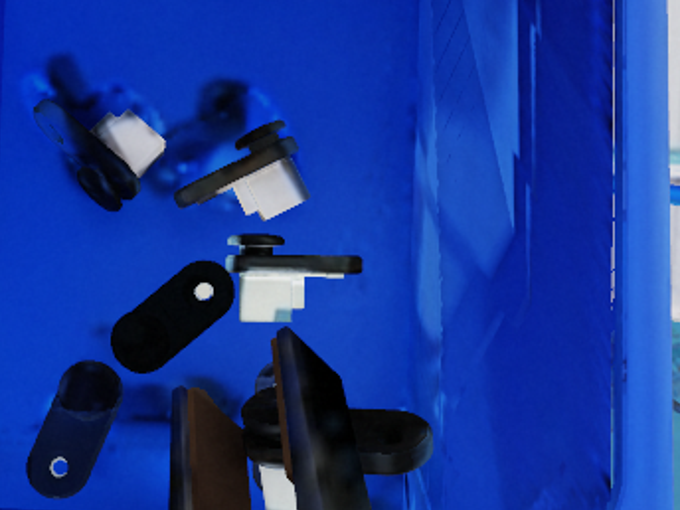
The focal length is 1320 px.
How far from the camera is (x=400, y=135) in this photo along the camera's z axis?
0.535m

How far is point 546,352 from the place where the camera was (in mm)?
387

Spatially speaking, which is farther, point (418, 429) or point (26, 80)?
point (26, 80)

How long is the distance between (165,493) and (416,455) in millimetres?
180

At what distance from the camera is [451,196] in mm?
468

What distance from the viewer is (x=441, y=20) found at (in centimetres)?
50.5

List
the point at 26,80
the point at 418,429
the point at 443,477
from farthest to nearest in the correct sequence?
1. the point at 26,80
2. the point at 443,477
3. the point at 418,429

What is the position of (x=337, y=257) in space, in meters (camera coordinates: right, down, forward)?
(-0.001, 0.001, 0.501)

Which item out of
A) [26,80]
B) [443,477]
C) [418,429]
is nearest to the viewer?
[418,429]

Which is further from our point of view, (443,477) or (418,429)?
(443,477)

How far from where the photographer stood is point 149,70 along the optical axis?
0.534 meters

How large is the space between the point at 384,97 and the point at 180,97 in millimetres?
83

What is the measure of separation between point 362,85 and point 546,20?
144mm

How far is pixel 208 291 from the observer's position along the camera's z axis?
49.3 cm

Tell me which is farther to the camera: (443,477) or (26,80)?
(26,80)

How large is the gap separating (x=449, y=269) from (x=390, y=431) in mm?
109

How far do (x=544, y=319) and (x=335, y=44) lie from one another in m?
0.196

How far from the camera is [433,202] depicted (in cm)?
48.5

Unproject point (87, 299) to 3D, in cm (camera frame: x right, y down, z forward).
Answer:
(-9.9, 1.7, 51.6)

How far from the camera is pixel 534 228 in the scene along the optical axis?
404 millimetres

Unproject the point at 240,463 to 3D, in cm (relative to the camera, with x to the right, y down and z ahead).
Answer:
(-2.7, 5.7, 36.0)

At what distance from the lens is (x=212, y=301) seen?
0.492m

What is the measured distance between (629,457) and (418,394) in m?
0.162
